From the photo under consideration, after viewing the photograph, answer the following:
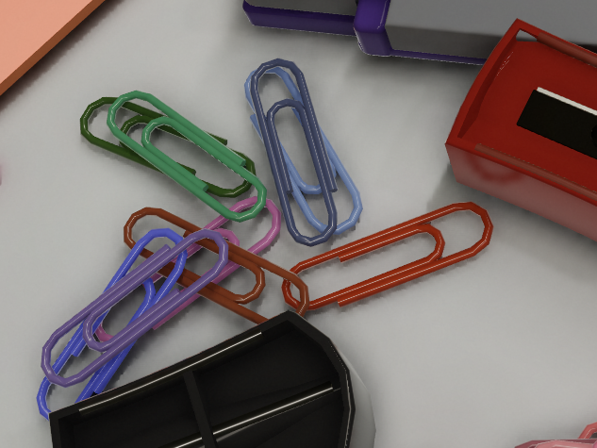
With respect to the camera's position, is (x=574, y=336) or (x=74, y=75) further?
(x=74, y=75)

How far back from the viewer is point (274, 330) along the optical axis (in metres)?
0.143

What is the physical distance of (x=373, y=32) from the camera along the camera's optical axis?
15.7 cm

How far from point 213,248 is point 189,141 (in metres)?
0.019

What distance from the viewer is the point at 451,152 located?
147mm

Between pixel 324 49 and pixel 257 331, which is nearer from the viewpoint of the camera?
pixel 257 331

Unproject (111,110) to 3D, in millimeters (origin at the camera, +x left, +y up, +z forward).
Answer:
(27, 16, 171)

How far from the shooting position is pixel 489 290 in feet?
0.497

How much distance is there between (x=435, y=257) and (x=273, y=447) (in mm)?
32

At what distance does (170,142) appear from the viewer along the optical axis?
171 mm

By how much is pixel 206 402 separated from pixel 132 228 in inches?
1.24

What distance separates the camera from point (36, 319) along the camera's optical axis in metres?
0.166

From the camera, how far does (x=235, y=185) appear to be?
166mm

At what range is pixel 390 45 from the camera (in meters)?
0.161

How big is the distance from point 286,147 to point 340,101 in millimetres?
10

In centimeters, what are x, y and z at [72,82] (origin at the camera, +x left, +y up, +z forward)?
(3.4, 2.1, 17.9)
